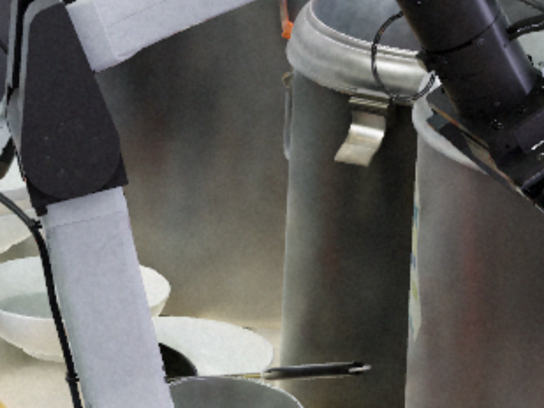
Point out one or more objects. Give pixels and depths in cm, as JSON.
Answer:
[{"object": "black ladle", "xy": [273, 371], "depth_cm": 357.7}, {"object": "white bowl", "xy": [46, 342], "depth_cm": 379.2}]

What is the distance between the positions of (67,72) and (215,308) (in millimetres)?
1180

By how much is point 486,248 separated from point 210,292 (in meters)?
0.740

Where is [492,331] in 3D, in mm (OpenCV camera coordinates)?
(158, 92, 3224)

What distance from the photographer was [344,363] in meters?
3.520

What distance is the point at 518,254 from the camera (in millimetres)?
3192

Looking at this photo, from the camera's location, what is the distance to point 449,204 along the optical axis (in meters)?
3.244

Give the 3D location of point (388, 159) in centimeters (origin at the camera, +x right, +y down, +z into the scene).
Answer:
(9.1, -3.5, 351.7)

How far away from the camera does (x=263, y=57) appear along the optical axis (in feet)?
12.627

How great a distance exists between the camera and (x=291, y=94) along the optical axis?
144.50 inches

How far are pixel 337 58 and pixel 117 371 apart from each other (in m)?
0.727

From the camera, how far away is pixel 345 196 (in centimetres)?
354.9

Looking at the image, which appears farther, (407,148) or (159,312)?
(159,312)

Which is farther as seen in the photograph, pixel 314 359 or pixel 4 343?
pixel 4 343

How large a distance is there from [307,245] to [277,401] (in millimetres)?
140

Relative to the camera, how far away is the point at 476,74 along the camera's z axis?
2828 mm

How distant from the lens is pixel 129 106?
3921 millimetres
